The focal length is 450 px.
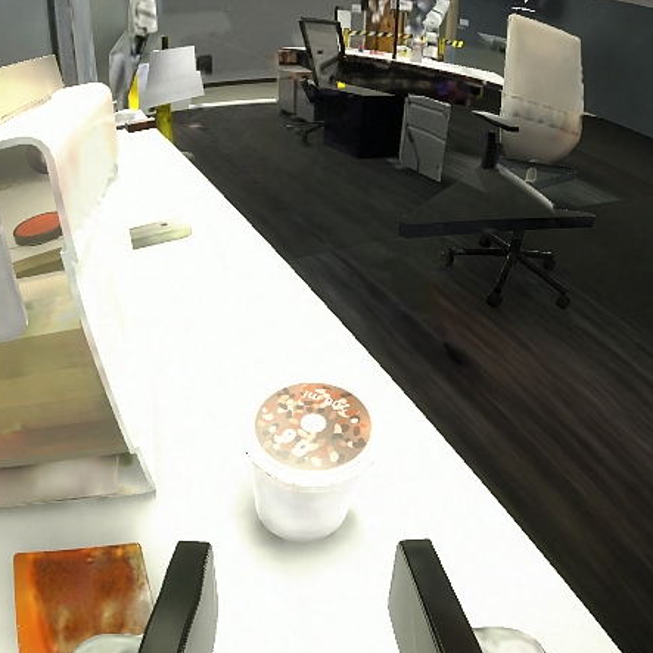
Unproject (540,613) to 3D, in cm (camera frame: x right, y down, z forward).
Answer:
(7.9, 10.2, 12.9)

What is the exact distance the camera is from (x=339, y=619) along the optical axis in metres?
0.129

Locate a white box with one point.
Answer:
(31, 426)

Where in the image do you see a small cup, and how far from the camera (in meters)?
(305, 423), 0.140 meters

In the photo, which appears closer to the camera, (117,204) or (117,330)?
(117,330)

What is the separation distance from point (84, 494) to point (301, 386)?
3.89 inches

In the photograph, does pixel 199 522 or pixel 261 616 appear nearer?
pixel 261 616

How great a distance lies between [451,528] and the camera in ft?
0.523

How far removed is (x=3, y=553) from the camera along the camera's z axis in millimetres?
129

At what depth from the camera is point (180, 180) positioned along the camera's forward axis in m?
0.455

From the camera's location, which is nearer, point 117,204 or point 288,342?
point 117,204

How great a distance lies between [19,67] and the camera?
4.00 inches

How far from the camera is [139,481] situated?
164mm

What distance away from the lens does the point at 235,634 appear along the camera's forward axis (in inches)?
4.81

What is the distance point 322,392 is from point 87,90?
145 mm

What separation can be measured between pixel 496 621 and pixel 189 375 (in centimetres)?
17.7

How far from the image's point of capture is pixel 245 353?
23.6cm

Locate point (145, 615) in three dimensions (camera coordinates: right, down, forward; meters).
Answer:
(-0.054, 0.089, 0.112)

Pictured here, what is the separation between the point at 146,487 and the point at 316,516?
0.235ft
